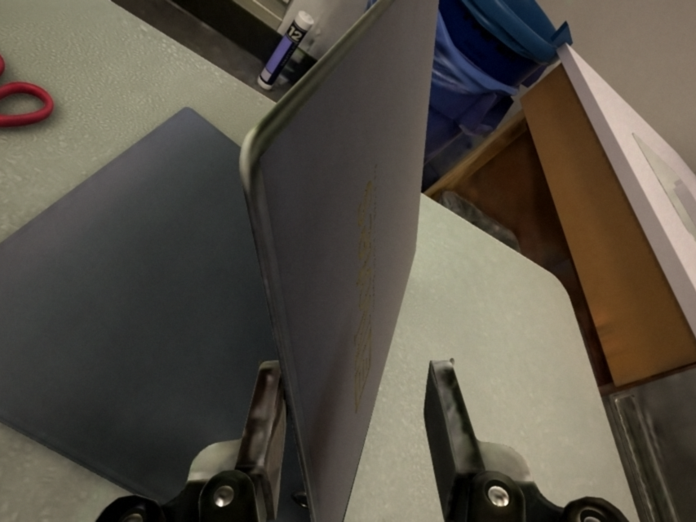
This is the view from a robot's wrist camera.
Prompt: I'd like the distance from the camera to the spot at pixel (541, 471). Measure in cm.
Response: Somewhere near 46.2 centimetres.

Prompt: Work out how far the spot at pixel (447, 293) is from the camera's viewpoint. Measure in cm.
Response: 52.2 centimetres from the camera.

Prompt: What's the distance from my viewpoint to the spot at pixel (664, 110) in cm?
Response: 145.1 centimetres.

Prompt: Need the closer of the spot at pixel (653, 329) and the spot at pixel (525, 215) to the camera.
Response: Closer: the spot at pixel (653, 329)

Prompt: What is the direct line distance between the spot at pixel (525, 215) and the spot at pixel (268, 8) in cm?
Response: It's about 125.0 centimetres.

